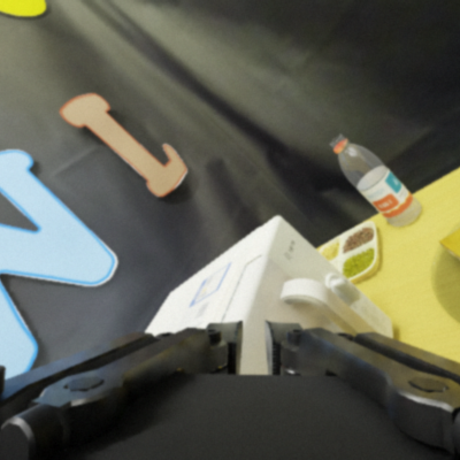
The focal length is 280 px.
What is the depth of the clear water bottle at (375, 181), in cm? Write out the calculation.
True span ≈ 22.1 cm
Opposite edges: (333, 138), (412, 220)
Span in the image = √((412 - 333)² + (220 - 138)²) = 114 px
Distance = focal length × true span / span in the image = 280 × 22.1 / 114 = 54.3 cm
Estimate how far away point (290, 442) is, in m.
0.039
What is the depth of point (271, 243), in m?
0.307
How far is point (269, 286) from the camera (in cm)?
26.6
